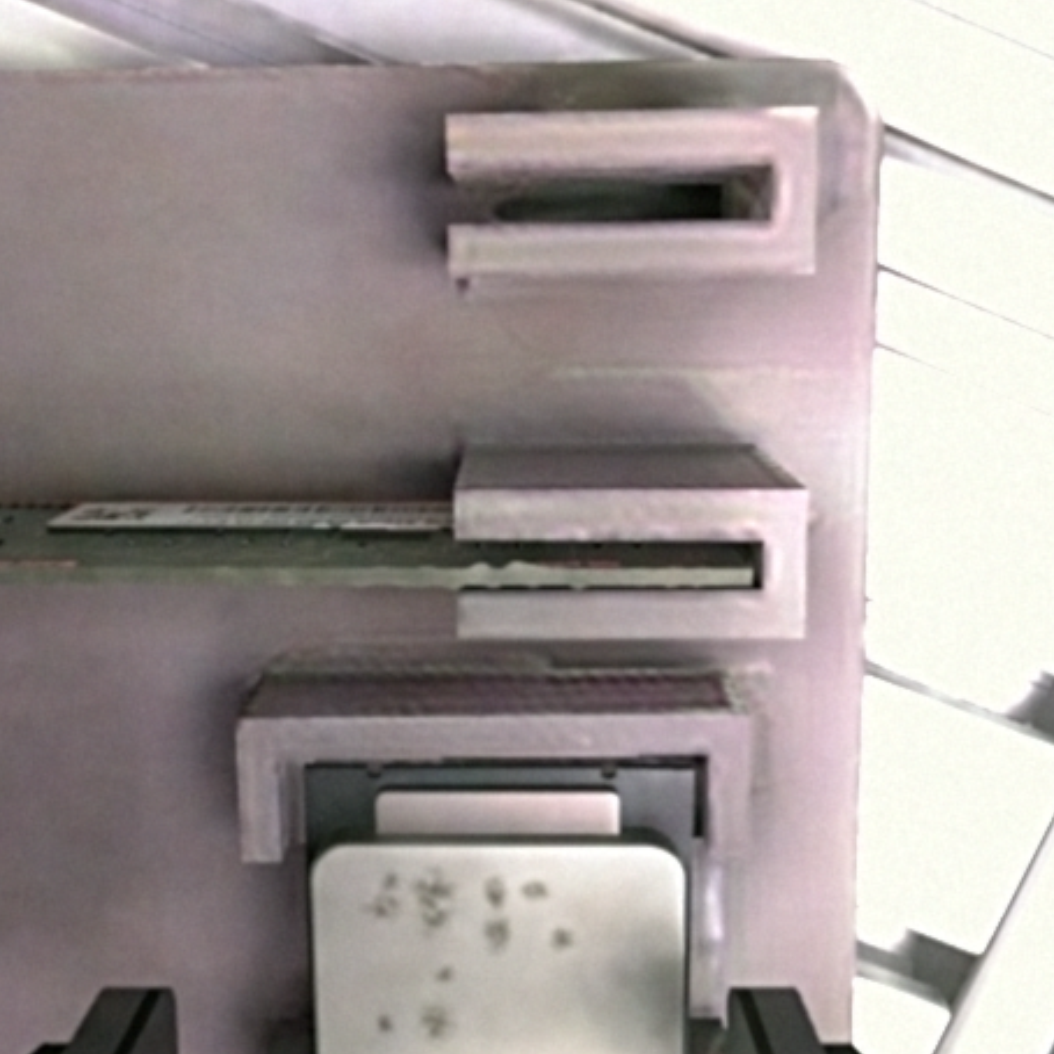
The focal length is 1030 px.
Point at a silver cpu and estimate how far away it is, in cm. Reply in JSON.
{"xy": [572, 918], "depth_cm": 11.6}
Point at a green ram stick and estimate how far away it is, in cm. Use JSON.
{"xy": [217, 539], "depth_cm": 10.8}
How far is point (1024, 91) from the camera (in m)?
0.126
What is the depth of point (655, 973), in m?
0.117
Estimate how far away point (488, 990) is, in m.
0.118
